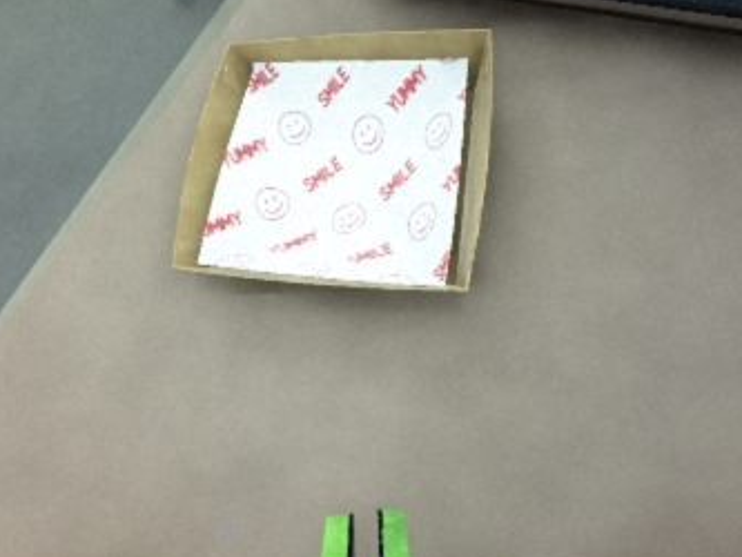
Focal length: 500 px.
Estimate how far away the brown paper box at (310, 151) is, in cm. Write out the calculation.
True size ≈ 15.1 cm
Edge pixels: (194, 144), (487, 162)
Size in the image = √((487 − 194)² + (162 − 144)²) = 294 px
Depth = focal length × true size / size in the image = 500 × 15.1 / 294 = 25.7 cm
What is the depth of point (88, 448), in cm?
26.0
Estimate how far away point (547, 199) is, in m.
0.241
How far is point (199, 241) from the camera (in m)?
0.253
